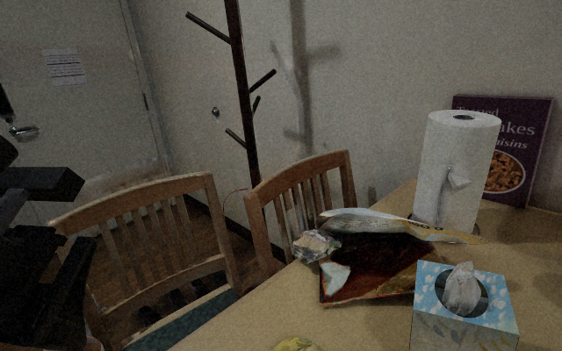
1. How far back from the lens is the wooden chair seen at (90,217)? (in mm)
approximately 862 mm
2. In the actual world, the coat stand seen at (239,62) is how far from the wooden chair seen at (90,217)? (in mm)
approximately 691 mm
3. How far is the paper towel roll seen at (472,151) located from the food package seen at (353,220)? (in mm)
approximately 288 mm
4. From the crumpled silver bag seen at (307,251), how far is the spot at (285,59)? (in mm)
approximately 933 mm
5. Give me the depth of the spot at (150,193). (in mm)
approximately 958 mm
6. The coat stand seen at (239,62) — depth? (in mm)
approximately 1102 mm
7. Camera-to-paper towel roll seen at (472,151) range? (in mm)
approximately 631 mm
8. Find how much deeper the spot at (251,248) is than the spot at (0,248) in this image. (in mm)
approximately 1808 mm
